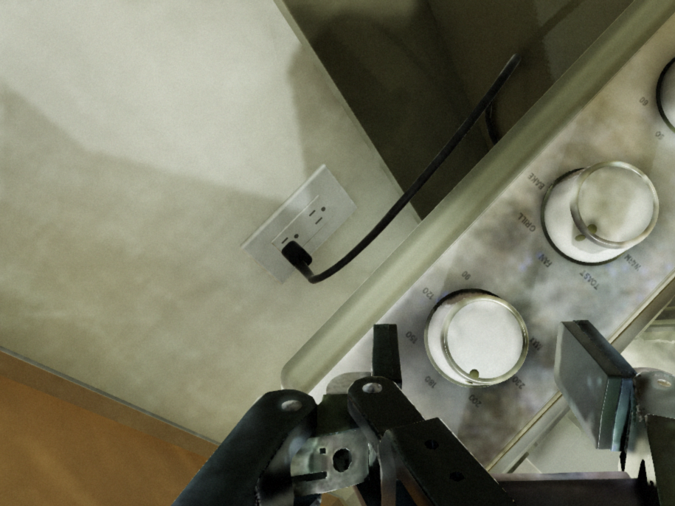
<question>Seen from my wrist camera, is pixel (x=439, y=244) above or below my line, and how far in cm? Just the number. Count up as positive.</question>
<answer>2.0</answer>
<question>Seen from my wrist camera, is pixel (x=570, y=283) above or below my line, and how far in cm? Just the number. Use signs: + is up.</question>
<answer>0.7</answer>
<question>Seen from my wrist camera, is pixel (x=111, y=365) above or below my line, and how far in cm? Just the number. Count up as positive.</question>
<answer>-14.4</answer>
<question>How far ahead of your fingertips is pixel (x=111, y=365), counting only the way the gripper faces in cm? Just the number.</question>
<answer>25.6</answer>
<question>In this picture, pixel (x=570, y=283) is left of the gripper or right?</question>
<answer>right</answer>
